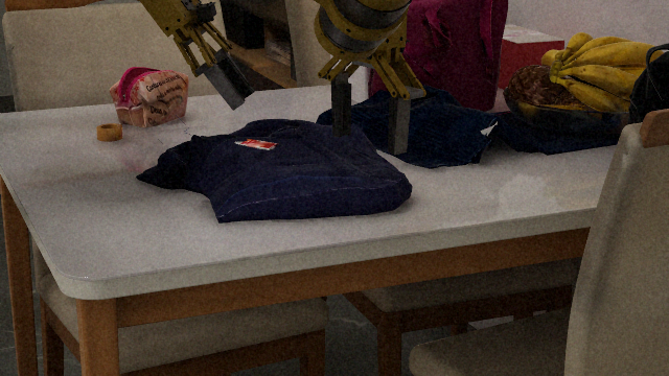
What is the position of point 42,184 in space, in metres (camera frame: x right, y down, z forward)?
(-0.429, -0.005, 1.726)

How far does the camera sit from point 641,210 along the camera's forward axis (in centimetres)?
148.7

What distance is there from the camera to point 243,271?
4.736 feet

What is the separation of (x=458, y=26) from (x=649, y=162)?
729 mm

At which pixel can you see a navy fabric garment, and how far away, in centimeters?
[228,173], 165.3 centimeters

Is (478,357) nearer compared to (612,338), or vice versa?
(612,338)

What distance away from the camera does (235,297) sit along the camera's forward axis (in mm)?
1498

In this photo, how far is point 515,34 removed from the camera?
2.377 m

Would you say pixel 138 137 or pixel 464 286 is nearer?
pixel 138 137

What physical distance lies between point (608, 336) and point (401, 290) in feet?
2.232

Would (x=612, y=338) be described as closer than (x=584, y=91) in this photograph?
Yes

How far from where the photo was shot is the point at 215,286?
148.3 cm

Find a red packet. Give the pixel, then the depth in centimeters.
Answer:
(273, 145), 173.5 centimeters

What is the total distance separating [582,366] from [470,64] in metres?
0.730

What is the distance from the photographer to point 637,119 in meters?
1.889

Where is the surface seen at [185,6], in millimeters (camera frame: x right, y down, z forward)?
(-219, -266, 1726)

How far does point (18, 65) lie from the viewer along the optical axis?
2.208 m

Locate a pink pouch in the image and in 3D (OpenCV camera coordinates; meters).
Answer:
(154, 99), at (-0.314, -0.154, 2.048)

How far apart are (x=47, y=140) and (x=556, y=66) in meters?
0.867

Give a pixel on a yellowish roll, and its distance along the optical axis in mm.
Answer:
[114, 130], 1957 mm

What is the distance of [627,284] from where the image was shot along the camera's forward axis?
61.04 inches
